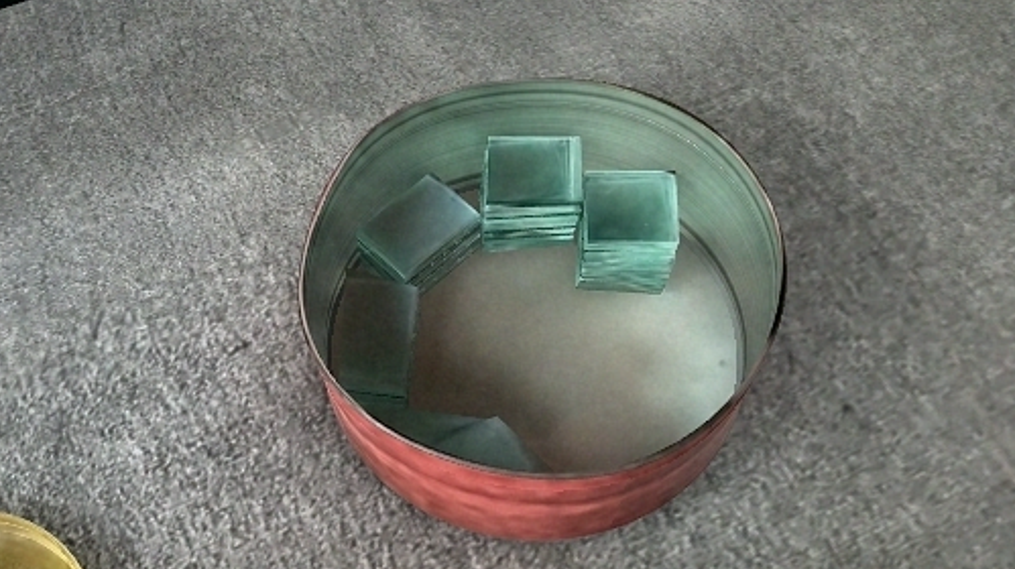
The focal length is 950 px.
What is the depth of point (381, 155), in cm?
50.1
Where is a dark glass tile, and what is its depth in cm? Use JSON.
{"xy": [438, 224], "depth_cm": 51.2}
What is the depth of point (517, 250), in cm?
53.7
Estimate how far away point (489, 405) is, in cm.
49.1
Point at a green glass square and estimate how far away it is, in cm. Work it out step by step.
Pixel: (550, 159)
Opposite edges: (488, 170), (581, 170)
Size in pixels = 581 − 488 = 93 px
True size ≈ 4.9 cm
Distance from the camera = focal length × true size ÷ size in pixels = 950 × 4.9 ÷ 93 = 50.1 cm
